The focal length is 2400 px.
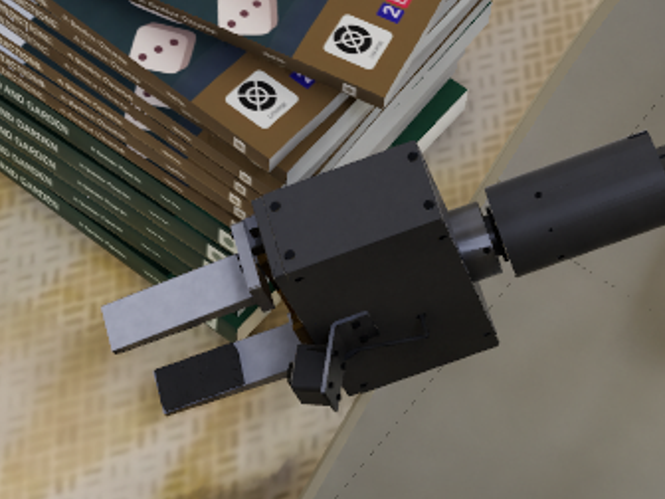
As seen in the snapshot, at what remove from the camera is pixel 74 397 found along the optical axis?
4.227ft

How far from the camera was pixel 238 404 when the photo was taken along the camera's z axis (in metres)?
1.293

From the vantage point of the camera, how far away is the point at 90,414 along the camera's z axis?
4.211ft

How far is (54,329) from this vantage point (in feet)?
4.295

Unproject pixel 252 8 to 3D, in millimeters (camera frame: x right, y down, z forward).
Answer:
(-40, -120, 1198)

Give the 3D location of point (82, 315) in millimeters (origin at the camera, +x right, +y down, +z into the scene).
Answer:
(-137, 36, 1315)

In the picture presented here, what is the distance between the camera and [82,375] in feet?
4.251

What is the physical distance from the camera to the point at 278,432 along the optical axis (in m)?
1.286

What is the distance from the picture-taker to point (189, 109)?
1185mm

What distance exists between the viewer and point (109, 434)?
4.194 feet
